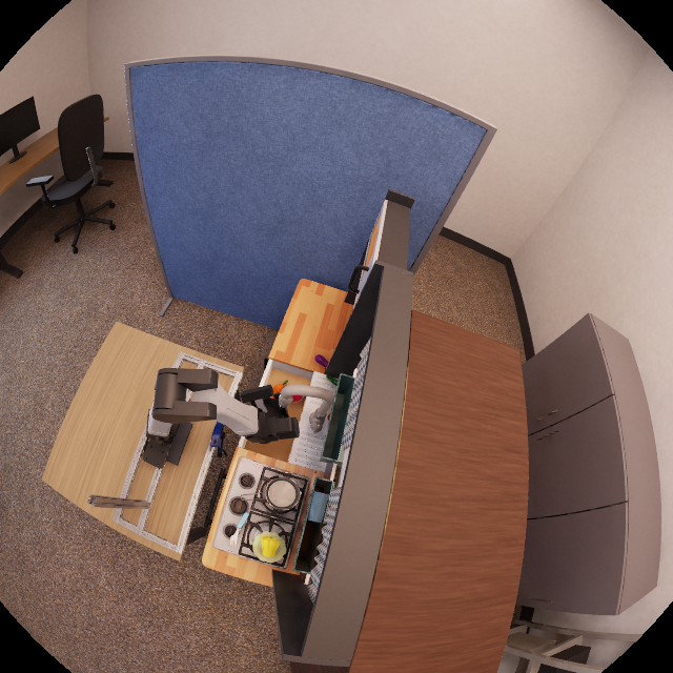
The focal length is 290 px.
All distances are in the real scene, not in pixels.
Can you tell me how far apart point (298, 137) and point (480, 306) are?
1971mm

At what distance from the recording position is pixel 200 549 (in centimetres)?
97.1

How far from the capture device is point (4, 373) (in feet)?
3.306

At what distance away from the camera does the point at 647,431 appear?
74.2cm

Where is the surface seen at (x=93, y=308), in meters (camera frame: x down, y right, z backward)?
(-0.178, -1.554, -1.427)

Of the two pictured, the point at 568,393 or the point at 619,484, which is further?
the point at 568,393

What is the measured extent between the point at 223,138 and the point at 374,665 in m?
1.526

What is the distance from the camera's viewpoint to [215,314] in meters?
1.620

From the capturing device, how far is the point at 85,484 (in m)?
0.593

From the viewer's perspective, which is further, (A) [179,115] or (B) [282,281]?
(B) [282,281]

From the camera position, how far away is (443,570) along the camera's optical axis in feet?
1.716

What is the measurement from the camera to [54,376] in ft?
3.749

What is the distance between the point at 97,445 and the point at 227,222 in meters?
0.948

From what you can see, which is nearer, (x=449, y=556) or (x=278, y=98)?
(x=449, y=556)

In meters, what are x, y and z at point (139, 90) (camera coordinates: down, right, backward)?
(-0.849, -0.682, -0.599)

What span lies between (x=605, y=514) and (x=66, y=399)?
8.328 ft

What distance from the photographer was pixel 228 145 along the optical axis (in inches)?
31.05
